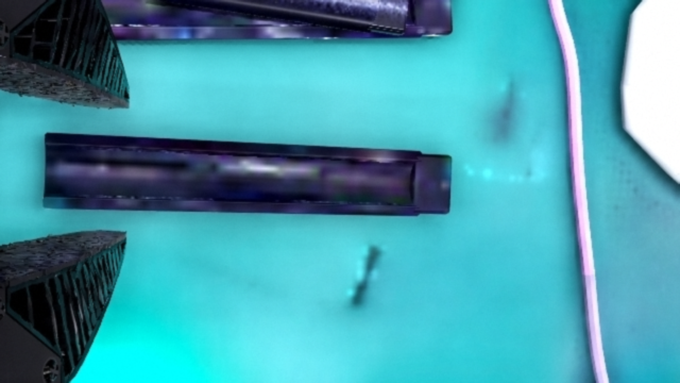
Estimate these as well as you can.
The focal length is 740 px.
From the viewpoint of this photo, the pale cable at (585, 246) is 27.5cm away.
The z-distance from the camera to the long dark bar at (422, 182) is 25.0cm.
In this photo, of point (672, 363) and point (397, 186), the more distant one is point (672, 363).
